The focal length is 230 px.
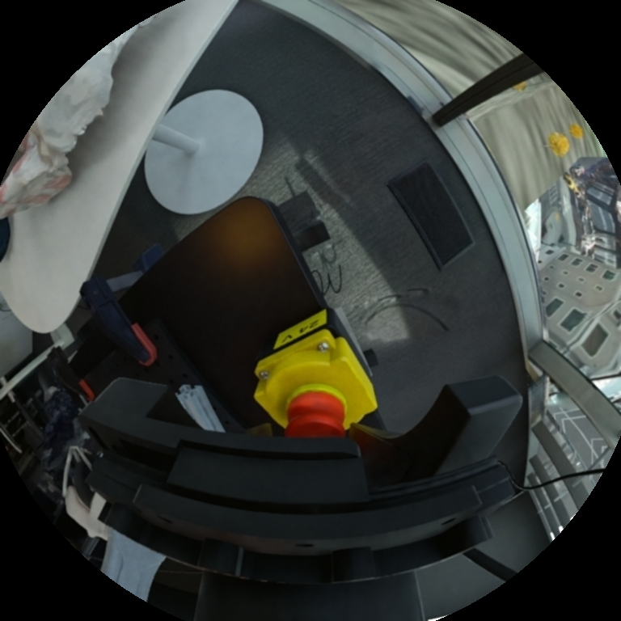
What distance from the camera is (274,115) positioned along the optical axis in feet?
2.424

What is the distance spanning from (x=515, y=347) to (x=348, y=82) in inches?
73.04

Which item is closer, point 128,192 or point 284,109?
point 284,109

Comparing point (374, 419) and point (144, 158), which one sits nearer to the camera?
point (374, 419)

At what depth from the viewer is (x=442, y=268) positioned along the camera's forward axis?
982mm

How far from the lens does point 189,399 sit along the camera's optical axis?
0.627 feet

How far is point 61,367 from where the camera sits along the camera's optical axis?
20.1cm

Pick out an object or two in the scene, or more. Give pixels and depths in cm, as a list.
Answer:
- emergency stop button [332,395]: 13.7 cm

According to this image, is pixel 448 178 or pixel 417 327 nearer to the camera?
pixel 448 178

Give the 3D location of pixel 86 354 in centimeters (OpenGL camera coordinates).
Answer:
(-34.5, -6.8, -23.0)

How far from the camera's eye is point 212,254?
6.74 inches

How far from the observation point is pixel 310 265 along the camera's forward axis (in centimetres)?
101.1

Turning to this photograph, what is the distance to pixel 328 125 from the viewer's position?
756 mm

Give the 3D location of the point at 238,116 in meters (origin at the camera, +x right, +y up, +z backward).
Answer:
(-0.319, 0.858, -0.728)

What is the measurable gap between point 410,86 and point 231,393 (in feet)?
4.104

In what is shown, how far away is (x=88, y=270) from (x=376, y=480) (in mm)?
326

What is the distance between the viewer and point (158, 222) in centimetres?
93.7

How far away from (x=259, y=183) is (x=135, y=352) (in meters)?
0.907
